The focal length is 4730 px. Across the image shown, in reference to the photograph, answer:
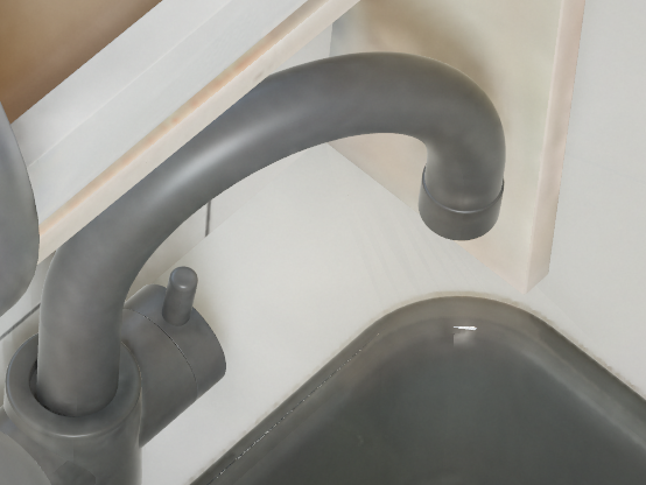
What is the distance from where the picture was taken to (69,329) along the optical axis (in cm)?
115.8

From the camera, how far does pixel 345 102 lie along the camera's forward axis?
1136 mm

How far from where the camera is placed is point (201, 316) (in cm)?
121.8

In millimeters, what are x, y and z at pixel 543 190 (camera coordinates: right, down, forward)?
(58, -14, 1238)

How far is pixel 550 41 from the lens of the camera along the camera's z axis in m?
1.187

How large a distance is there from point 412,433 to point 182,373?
0.092 m

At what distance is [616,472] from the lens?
1.255m

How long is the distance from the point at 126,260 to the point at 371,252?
15.3cm

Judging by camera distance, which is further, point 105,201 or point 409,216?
point 409,216

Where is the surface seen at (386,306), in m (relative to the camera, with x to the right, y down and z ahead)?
(0.017, 0.017, 1.271)

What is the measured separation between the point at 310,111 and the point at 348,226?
155 mm

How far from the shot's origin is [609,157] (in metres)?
1.301

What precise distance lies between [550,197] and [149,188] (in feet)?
0.502

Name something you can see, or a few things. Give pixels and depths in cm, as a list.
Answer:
- tap spout (316, 92): 113.3 cm
- tap lever (182, 281): 119.9 cm

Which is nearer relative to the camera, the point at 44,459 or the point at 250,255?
the point at 44,459

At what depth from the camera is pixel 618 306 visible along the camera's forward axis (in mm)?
1274

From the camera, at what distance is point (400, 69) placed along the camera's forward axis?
1147 millimetres
